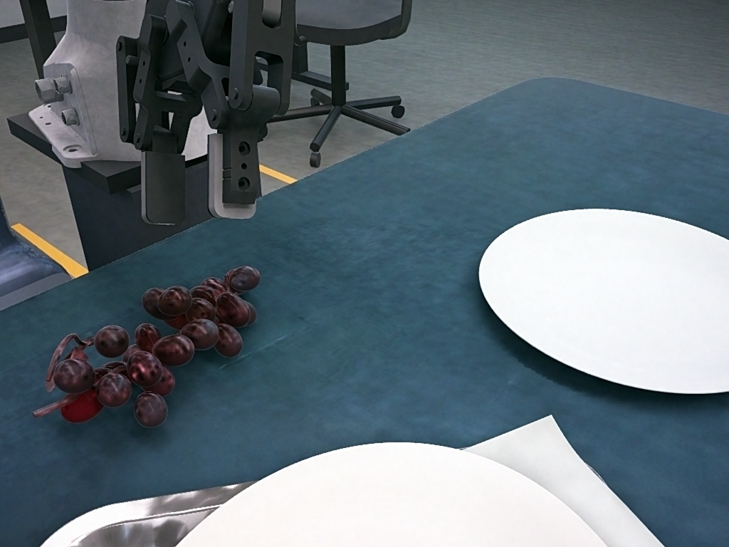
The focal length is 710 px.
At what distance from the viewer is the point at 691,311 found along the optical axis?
46.1cm

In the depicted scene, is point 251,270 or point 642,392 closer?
point 642,392

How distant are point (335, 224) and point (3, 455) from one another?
11.50 inches

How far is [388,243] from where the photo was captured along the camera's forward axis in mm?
541

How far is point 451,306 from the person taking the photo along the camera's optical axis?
18.59 inches

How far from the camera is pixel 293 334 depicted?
0.45m

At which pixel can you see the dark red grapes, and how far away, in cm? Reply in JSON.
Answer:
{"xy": [87, 404], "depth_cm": 35.3}

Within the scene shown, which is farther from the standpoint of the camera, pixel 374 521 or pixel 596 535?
pixel 374 521

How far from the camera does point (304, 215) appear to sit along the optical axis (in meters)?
0.58

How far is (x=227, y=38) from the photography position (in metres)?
0.33

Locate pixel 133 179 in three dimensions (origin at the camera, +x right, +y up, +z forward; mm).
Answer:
(-205, 84, 626)

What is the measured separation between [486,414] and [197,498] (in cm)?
15.9

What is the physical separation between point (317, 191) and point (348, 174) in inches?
1.73

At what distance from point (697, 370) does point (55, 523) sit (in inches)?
13.69

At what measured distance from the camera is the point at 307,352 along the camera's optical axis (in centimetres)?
43.2

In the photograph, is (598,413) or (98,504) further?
(598,413)

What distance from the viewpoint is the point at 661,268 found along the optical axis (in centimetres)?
50.5

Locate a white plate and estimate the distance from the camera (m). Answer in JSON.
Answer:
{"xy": [673, 276], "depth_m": 0.496}

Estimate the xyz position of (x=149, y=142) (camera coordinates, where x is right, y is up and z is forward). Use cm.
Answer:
(-11.3, 6.9, 37.3)
